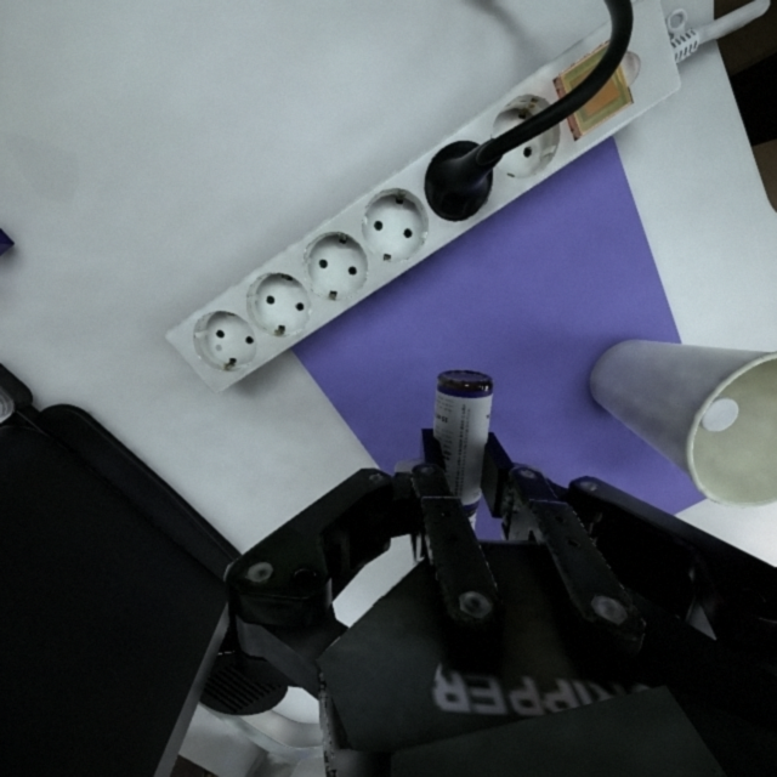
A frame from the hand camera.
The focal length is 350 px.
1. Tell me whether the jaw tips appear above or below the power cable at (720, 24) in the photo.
below
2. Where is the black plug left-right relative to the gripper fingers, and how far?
0.3 centimetres to the left
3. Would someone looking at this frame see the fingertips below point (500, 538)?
no
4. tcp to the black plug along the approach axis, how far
6.0 centimetres
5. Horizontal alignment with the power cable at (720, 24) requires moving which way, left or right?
right
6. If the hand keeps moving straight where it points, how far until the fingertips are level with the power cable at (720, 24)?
10.0 centimetres
